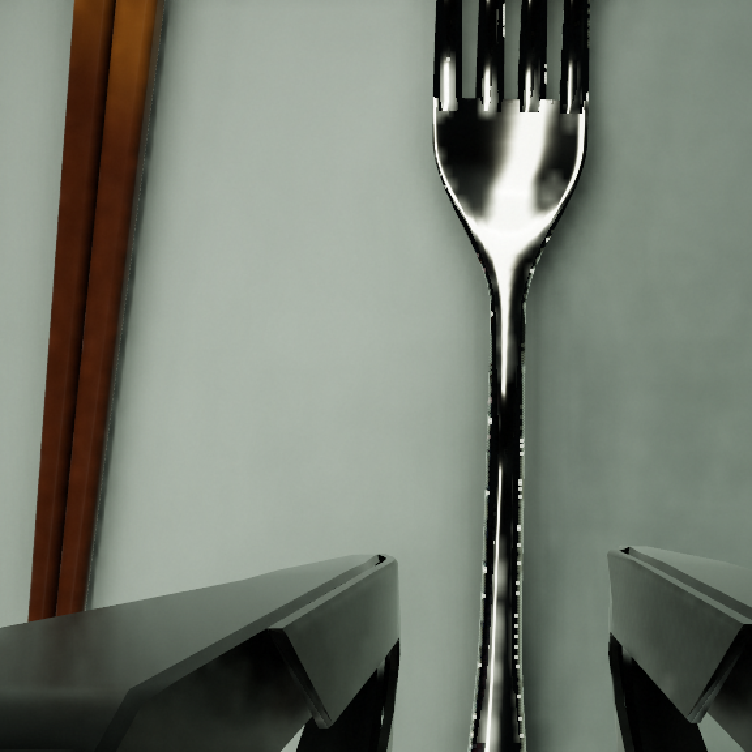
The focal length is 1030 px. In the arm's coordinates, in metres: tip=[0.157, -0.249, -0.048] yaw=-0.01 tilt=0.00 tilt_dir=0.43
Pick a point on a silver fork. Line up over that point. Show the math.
Silver fork: at (503, 161)
Spot straight below the gripper: (505, 475)
Error right in the image ~ 0.000 m
Error up in the image ~ 0.049 m
Image right, in the arm's axes = (cos(yaw), sin(yaw)) = (cos(-0.01), sin(-0.01)) = (1.000, -0.010)
Image up, in the arm's axes = (-sin(yaw), cos(yaw)) = (0.010, 1.000)
Move = error right * image right + error up * image up = 0.000 * (1.000, -0.010) + 0.049 * (0.010, 1.000) = (0.000, 0.049) m
Goal = tip + move = (0.157, -0.249) + (0.000, 0.049) = (0.157, -0.200) m
Length of the move = sqrt(0.000**2 + 0.049**2) = 0.049 m
Lined up to begin with (within 0.02 m)? 0.049 >= 0.02, so no
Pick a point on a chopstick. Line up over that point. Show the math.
Chopstick: at (82, 213)
Spot straight below the gripper: (505, 475)
Error right in the image ~ -0.067 m
Error up in the image ~ 0.040 m
Image right, in the arm's axes = (cos(yaw), sin(yaw)) = (cos(-0.01), sin(-0.01)) = (1.000, -0.010)
Image up, in the arm's axes = (-sin(yaw), cos(yaw)) = (0.010, 1.000)
Move = error right * image right + error up * image up = -0.067 * (1.000, -0.010) + 0.040 * (0.010, 1.000) = (-0.067, 0.041) m
Goal = tip + move = (0.157, -0.249) + (-0.067, 0.041) = (0.090, -0.208) m
Length of the move = sqrt((-0.067)**2 + 0.041**2) = 0.079 m
Lined up to begin with (within 0.02 m)? 0.079 >= 0.02, so no
